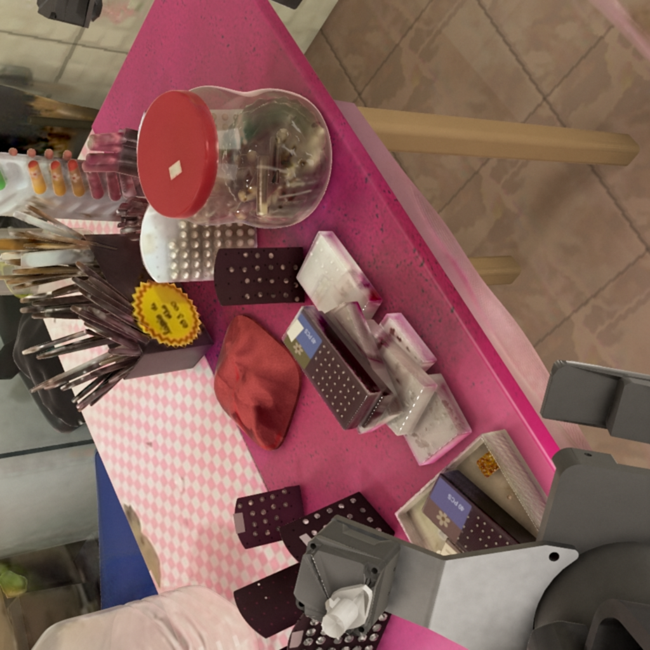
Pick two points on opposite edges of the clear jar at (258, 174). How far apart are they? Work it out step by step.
Real size ≈ 13.6 cm
Edge pixels: (257, 227), (261, 88)
Apparent size = sqrt((261 - 257)^2 + (227 - 88)^2) = 139 px
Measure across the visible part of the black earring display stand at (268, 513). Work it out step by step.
Real size ≈ 5.3 cm
Edge pixels: (263, 492), (275, 541)
Apparent size = sqrt((275 - 263)^2 + (541 - 492)^2) = 50 px
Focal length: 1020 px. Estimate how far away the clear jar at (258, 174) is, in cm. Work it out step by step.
Depth = focal length * real size / apparent size = 1020 * 13.6 / 139 = 99.8 cm
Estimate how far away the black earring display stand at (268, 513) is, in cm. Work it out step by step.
Depth = focal length * real size / apparent size = 1020 * 5.3 / 50 = 108.1 cm
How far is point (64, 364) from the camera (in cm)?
148.6
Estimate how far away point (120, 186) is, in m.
1.280
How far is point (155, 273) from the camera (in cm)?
107.6
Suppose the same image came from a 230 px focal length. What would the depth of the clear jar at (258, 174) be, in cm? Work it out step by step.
Depth = focal length * real size / apparent size = 230 * 13.6 / 139 = 22.5 cm
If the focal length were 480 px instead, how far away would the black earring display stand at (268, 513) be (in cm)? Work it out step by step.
Depth = focal length * real size / apparent size = 480 * 5.3 / 50 = 50.9 cm
